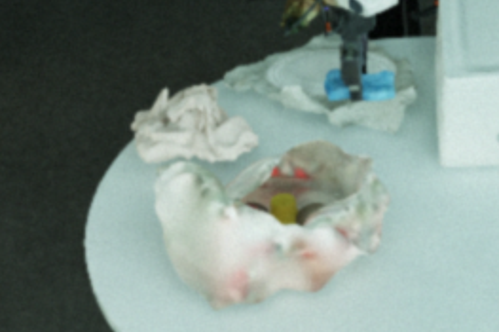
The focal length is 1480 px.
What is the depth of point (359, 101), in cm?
251.6
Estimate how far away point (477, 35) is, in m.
2.439
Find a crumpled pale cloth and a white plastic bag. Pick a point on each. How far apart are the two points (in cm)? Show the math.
Crumpled pale cloth: at (188, 114), depth ≈ 245.2 cm
White plastic bag: at (203, 209), depth ≈ 208.5 cm
Gap across the image ≈ 13.8 cm
Depth gap = 245.2 - 208.5 = 36.7 cm
Straight-line distance = √(gap across the image² + depth gap²) = √(13.8² + 36.7²) = 39.2 cm
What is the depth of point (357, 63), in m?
2.340
